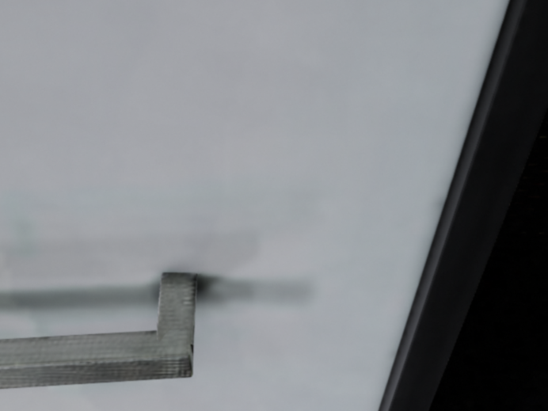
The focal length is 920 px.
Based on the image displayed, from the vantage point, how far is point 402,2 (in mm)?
223

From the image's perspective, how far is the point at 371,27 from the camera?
0.747 feet

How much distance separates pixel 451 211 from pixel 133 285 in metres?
0.105

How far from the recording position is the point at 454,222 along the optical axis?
0.273 meters

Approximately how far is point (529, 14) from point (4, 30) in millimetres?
127

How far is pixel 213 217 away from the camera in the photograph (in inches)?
10.94

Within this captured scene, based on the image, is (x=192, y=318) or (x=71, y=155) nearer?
(x=71, y=155)

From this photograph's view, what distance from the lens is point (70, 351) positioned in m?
0.278

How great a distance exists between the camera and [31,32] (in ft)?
0.742

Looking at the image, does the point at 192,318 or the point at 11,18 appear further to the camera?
the point at 192,318

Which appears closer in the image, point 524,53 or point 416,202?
point 524,53

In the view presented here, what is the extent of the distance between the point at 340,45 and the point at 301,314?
116mm

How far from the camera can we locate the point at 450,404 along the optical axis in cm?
46.1

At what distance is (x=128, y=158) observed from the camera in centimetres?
25.9

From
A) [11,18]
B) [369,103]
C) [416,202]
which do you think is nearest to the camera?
[11,18]

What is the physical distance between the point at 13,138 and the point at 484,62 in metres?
0.128

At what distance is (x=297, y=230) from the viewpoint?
0.284 m

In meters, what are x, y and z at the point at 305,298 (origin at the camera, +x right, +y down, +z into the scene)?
(0.011, 0.032, 0.310)

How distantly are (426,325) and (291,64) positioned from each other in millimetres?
119

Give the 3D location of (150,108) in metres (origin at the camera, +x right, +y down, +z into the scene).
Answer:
(-0.033, -0.026, 0.245)

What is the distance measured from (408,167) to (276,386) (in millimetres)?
123

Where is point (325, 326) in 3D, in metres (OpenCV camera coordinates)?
(0.018, 0.043, 0.322)

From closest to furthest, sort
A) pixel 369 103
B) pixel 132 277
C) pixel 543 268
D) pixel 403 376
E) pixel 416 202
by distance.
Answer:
pixel 369 103
pixel 416 202
pixel 132 277
pixel 403 376
pixel 543 268
